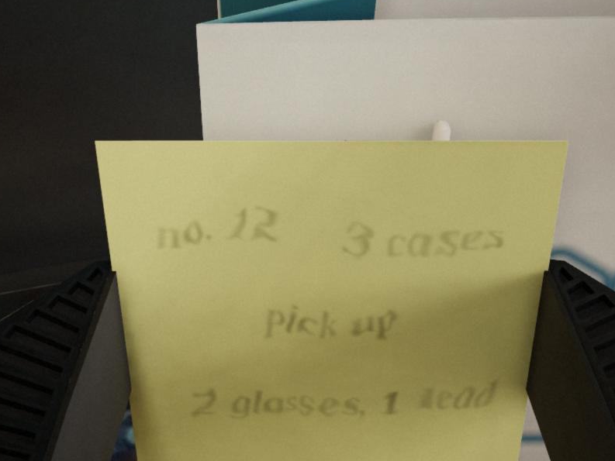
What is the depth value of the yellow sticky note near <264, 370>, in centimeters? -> Looks like 16.8 centimeters.
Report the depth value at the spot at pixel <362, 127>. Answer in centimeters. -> It's roughly 18.5 centimeters from the lens.
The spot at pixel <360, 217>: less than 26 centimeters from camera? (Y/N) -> Y.
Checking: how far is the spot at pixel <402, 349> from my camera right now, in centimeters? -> 16.5 centimeters, roughly.
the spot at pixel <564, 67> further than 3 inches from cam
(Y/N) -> Y.
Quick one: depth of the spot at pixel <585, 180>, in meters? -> I'd estimate 0.192 meters.
